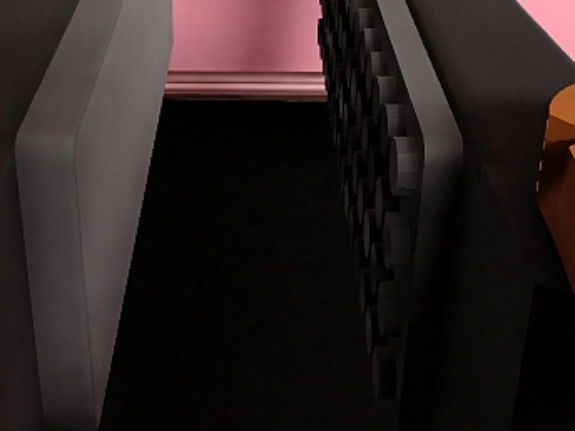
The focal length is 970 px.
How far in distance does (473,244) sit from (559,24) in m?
0.10

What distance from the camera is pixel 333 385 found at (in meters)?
0.34

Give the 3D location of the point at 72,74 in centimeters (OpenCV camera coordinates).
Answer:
(-1.2, -0.8, 5.5)

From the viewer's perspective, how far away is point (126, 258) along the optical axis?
0.07 meters

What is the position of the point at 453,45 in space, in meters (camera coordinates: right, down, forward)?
(0.010, -0.010, 0.058)

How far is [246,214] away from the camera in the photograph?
0.42m

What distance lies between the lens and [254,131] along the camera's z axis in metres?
0.47

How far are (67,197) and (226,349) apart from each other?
313 millimetres

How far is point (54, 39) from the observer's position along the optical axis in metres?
0.06

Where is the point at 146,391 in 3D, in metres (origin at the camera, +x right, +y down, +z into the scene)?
(-0.052, 0.064, 0.363)

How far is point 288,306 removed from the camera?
0.37 meters

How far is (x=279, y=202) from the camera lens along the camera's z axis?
425 millimetres

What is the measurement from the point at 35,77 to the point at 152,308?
1.155ft

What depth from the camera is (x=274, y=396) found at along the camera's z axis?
33.8cm

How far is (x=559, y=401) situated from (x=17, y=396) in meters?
0.03

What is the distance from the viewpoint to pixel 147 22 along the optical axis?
0.08m
